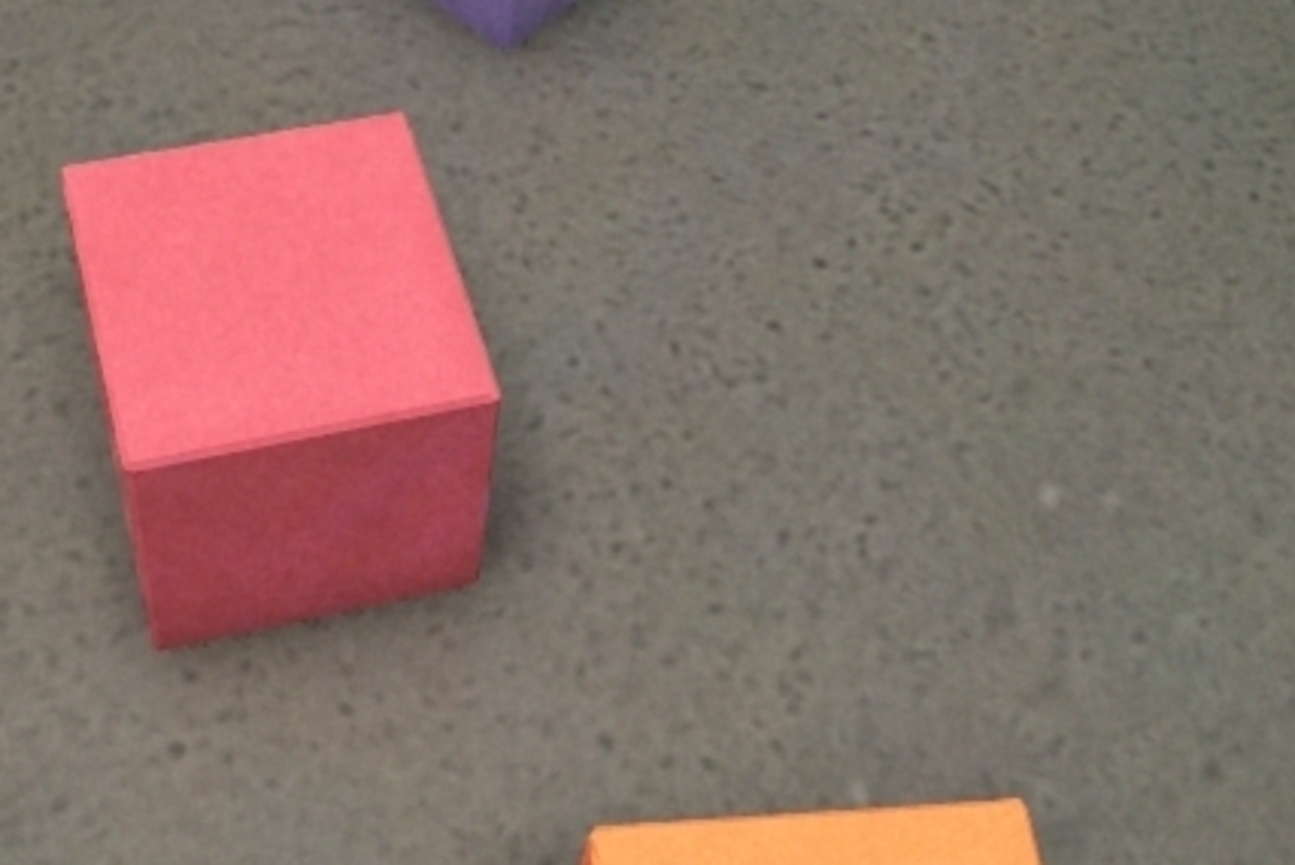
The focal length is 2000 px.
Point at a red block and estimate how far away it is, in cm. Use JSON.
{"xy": [274, 308], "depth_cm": 29.4}
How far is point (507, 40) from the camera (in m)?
0.400
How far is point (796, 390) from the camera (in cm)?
36.2
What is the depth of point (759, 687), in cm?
32.8
